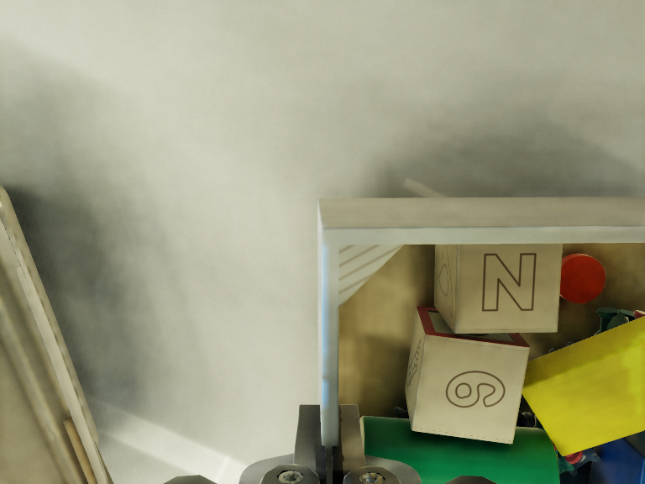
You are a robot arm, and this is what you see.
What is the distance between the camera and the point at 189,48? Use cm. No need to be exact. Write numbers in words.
Twenty-one centimetres.
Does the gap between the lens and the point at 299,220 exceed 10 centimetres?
Yes.
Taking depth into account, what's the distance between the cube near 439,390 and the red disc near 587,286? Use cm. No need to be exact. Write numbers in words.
Six centimetres.
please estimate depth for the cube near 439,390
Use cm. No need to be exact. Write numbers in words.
Seventeen centimetres.
